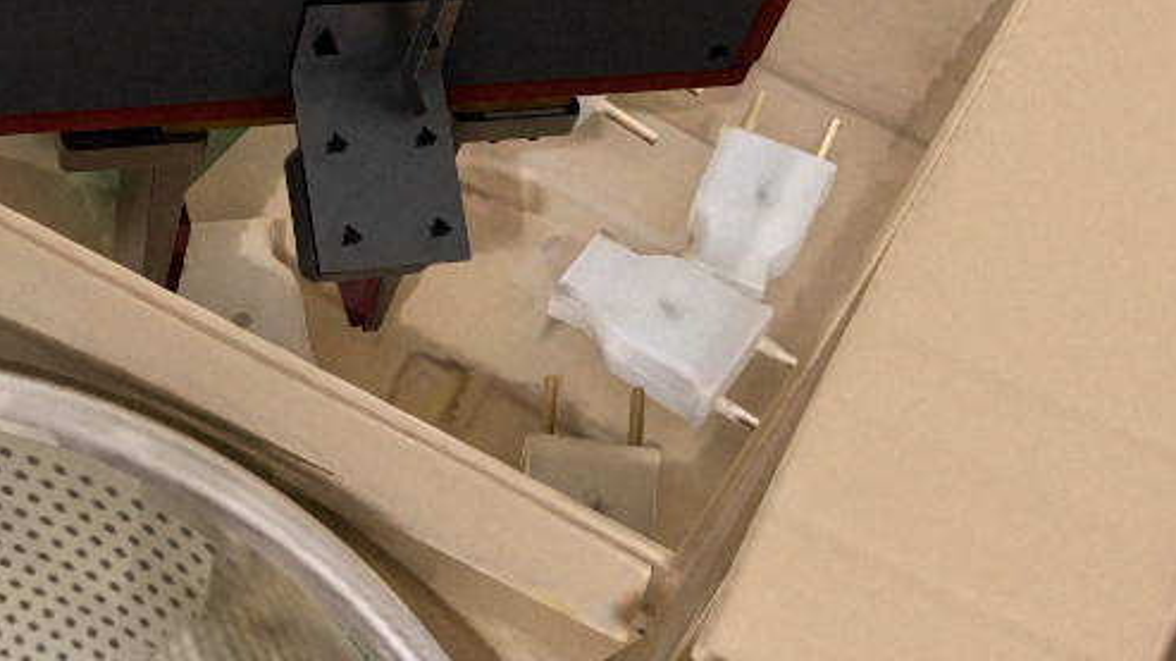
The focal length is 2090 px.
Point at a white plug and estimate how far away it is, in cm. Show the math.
Location: (661, 325)
Edges: (570, 265), (739, 372)
Apparent span = √((739 - 570)² + (372 - 265)²) = 200 px
Real span ≈ 4.4 cm
Distance = focal length × real span / apparent span = 2090 × 4.4 / 200 = 46.0 cm
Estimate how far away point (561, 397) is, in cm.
45.6
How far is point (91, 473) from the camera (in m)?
0.355
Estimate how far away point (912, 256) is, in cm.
36.7
